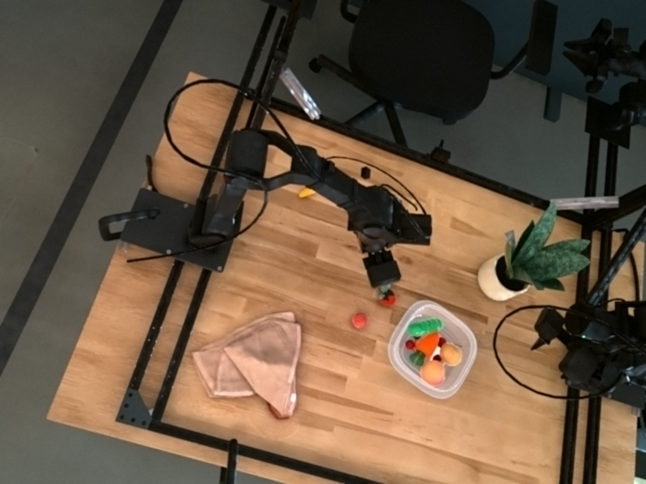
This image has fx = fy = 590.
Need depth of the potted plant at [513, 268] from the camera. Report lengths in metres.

1.27 metres.

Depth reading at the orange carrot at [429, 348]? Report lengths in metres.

1.24 metres.

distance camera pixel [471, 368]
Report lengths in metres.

1.30 metres.

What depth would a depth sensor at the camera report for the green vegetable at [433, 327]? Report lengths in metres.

1.25 metres.

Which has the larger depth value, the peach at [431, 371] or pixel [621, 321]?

The peach at [431, 371].

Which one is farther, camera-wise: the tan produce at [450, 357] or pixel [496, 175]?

Pixel [496, 175].

